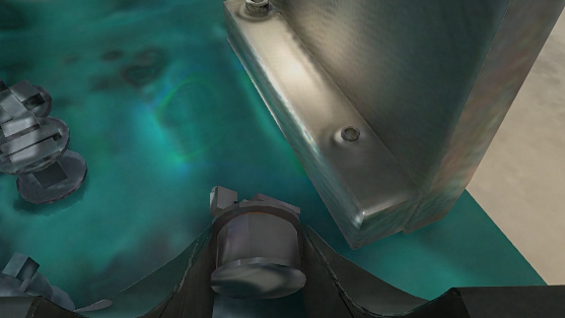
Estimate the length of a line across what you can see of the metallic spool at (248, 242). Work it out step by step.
Real size ≈ 2.8 cm
Edges: (217, 243), (298, 241)
Size in the image = √((298 - 217)² + (243 - 241)²) = 81 px
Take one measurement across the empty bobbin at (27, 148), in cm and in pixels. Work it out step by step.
Real size ≈ 3.8 cm
Edges: (6, 122), (66, 196)
Size in the image = √((66 - 6)² + (196 - 122)²) = 95 px
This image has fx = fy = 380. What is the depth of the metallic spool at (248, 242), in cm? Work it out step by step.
Distance from the camera = focal length · real size / size in the image = 380 · 2.8 / 81 = 13.1 cm
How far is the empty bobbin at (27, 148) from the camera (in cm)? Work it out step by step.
Distance from the camera = focal length · real size / size in the image = 380 · 3.8 / 95 = 15.2 cm
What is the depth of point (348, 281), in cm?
8.9
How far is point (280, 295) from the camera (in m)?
0.142
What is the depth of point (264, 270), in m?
0.123
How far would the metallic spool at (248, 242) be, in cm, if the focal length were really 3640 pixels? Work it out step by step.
Distance from the camera = focal length · real size / size in the image = 3640 · 2.8 / 81 = 125.8 cm
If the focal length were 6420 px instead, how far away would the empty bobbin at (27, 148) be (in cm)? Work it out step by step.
Distance from the camera = focal length · real size / size in the image = 6420 · 3.8 / 95 = 256.8 cm
